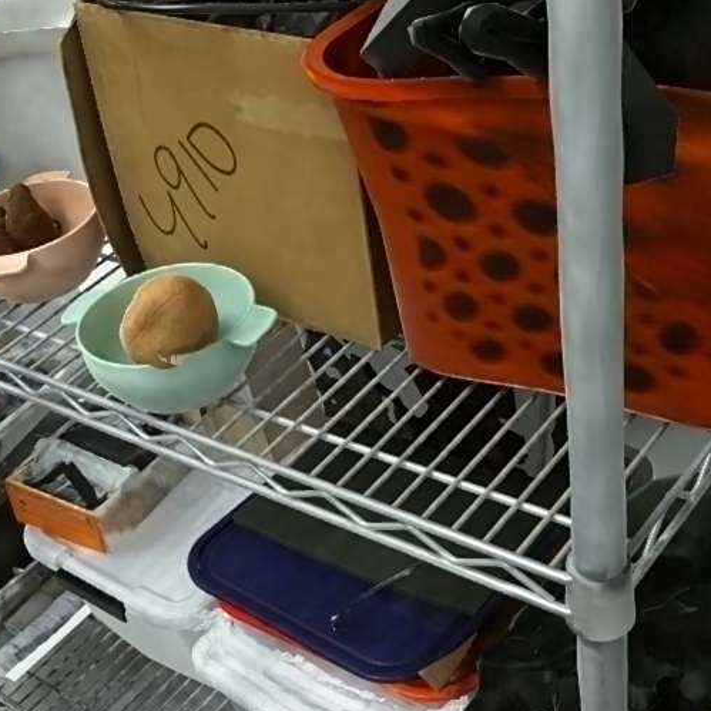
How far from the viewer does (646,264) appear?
625 mm

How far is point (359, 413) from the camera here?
131.4 cm

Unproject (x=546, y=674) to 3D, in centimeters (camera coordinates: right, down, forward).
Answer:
(15.7, 26.2, 97.6)

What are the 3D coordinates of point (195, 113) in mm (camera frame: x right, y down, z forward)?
(-103, -153, 786)

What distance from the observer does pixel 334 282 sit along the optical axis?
31.23 inches

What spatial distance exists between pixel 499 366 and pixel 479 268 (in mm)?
68

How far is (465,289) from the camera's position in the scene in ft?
2.301

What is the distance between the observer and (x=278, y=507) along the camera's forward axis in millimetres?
1245

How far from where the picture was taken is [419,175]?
65.8 centimetres

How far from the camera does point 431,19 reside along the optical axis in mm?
552

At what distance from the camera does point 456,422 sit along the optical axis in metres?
1.222

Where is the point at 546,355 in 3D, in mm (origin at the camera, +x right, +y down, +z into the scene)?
(108, 1, 700)

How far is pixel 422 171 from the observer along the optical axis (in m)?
0.655
